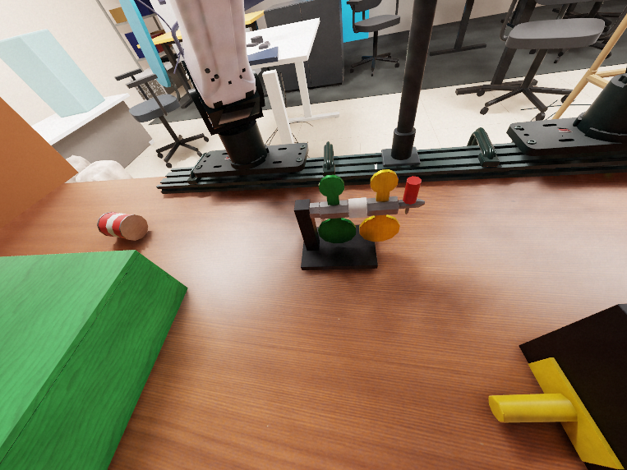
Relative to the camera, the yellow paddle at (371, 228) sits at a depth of 24.8 cm.
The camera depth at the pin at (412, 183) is 19.5 cm.
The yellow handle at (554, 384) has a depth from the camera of 15.8 cm.
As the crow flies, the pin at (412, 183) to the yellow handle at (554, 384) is 17.9 cm.
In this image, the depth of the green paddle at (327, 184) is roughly 20.4 cm.
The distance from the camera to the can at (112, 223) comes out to 33.8 cm.
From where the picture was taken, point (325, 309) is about 23.9 cm away.
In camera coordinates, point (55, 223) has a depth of 43.4 cm.
